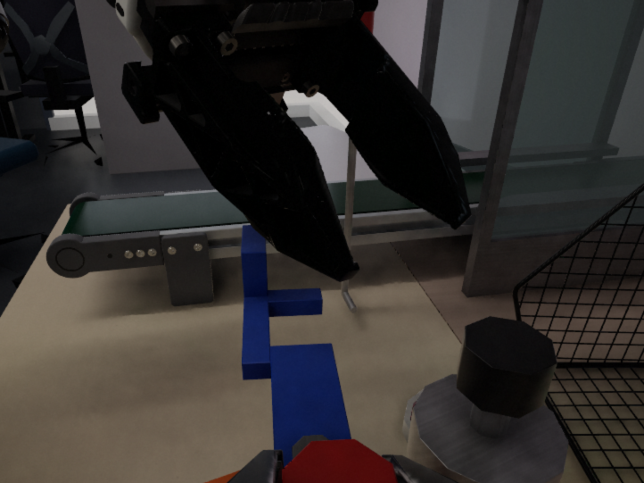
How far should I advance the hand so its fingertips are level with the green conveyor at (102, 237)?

Approx. 341 mm

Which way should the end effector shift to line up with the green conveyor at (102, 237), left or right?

Left

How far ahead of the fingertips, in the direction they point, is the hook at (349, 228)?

Approx. 332 mm

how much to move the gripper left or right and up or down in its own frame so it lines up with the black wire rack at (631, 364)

260 mm right / 116 mm down

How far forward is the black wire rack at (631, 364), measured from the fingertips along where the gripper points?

Approx. 278 mm

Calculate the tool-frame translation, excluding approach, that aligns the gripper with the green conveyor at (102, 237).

171 mm left / 27 mm down

